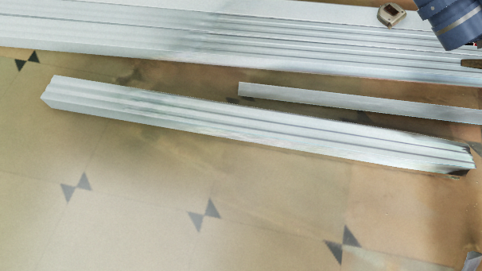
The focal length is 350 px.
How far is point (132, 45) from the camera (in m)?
0.928
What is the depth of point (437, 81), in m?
0.912
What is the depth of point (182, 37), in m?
0.945
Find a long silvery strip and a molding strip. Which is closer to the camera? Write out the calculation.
Long silvery strip: at (315, 97), depth ~ 88.3 cm
Molding strip: at (265, 130), depth ~ 80.1 cm
Comparison: 80.1 < 88.3
Closer: molding strip
